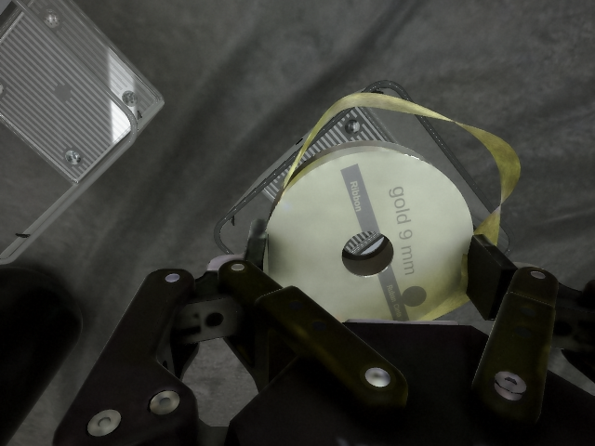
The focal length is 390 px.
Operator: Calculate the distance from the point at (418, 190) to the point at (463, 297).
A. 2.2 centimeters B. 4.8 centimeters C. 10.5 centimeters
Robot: B
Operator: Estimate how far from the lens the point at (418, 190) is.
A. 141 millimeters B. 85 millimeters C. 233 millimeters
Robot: A
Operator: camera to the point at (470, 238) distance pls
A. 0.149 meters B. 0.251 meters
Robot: A
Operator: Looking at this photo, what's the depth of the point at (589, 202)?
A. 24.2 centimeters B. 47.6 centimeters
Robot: A
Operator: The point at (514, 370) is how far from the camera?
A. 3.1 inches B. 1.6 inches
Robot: A
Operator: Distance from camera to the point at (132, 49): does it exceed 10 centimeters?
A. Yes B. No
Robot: A
